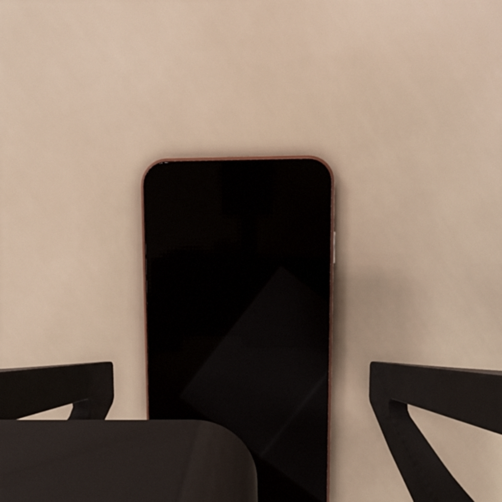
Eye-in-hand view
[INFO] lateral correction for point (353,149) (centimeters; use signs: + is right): 4.8
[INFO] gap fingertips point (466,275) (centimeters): 10.9
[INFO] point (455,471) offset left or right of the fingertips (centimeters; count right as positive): 9.8
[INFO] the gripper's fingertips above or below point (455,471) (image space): above
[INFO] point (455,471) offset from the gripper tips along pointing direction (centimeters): 3.1
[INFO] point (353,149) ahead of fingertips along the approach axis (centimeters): 3.1
